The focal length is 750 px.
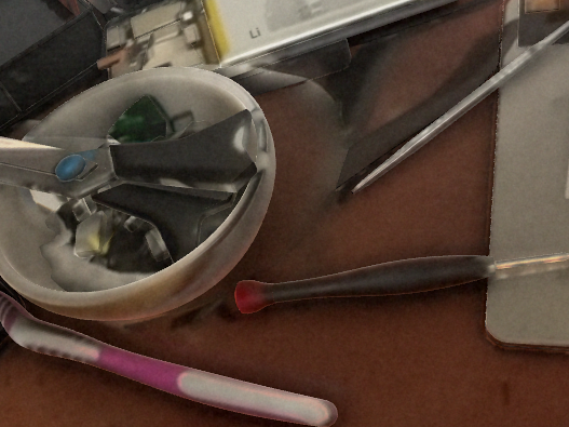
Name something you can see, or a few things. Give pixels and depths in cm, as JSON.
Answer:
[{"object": "pink toothbrush", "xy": [257, 404], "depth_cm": 22.6}, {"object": "small black screwdriver", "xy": [341, 284], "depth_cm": 24.4}, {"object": "scissors", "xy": [175, 184], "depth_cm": 25.2}]

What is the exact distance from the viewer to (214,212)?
0.26 metres

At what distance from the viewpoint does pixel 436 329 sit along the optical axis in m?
0.24

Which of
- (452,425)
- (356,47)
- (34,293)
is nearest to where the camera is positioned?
(452,425)

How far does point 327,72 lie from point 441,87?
50mm

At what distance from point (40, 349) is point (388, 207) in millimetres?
131

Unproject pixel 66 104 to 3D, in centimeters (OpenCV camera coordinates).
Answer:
(-8.8, -4.4, 30.0)

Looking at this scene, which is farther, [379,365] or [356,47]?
[356,47]

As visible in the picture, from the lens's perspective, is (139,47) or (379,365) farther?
(139,47)

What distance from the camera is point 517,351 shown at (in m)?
0.23

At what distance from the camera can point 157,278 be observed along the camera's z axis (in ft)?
0.77

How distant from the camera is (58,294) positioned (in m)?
0.24

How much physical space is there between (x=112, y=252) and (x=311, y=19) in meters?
0.13

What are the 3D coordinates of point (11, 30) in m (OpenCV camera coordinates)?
(-0.149, -0.099, 0.406)

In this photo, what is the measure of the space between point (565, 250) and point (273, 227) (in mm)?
102

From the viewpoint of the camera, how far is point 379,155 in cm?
28.3

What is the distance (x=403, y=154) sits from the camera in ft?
0.91

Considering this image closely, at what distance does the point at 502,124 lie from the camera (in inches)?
10.83
